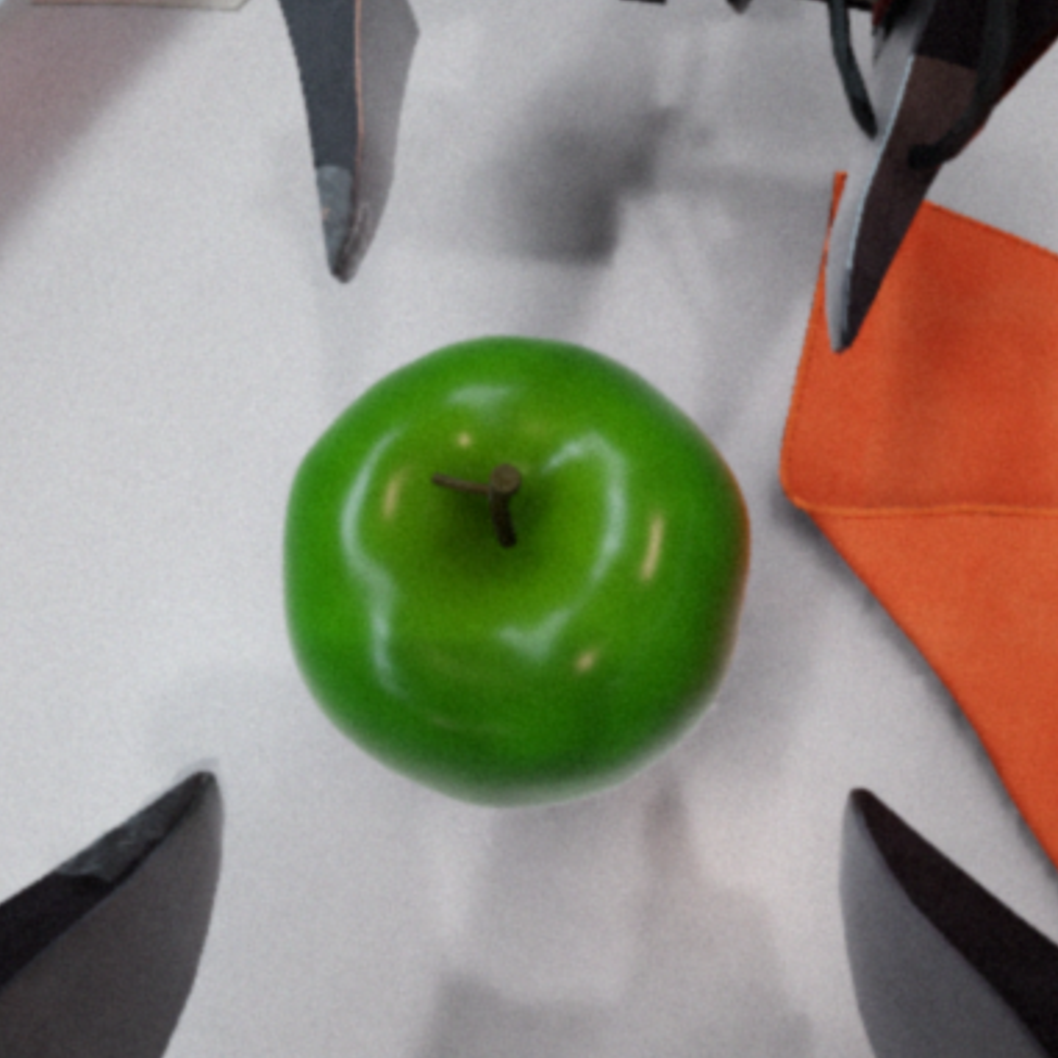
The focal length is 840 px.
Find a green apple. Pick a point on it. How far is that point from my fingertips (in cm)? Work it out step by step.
Where the fingertips would meet: pixel (533, 821), depth ≈ 10.8 cm
Green apple: pixel (487, 517), depth ≈ 12.9 cm
Ahead = object depth - fingertip depth = 12.9 - 10.8 = 2.1 cm
Right of the fingertips ≈ -0.8 cm
Down from the fingertips ≈ -4.1 cm
Distance = sqrt(ahead^2 + right^2 + down^2) = sqrt(2.1^2 + (-0.8)^2 + (-4.1)^2) = 4.7 cm
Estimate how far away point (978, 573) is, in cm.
18.1
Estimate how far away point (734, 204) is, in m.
0.230
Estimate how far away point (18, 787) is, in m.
0.169
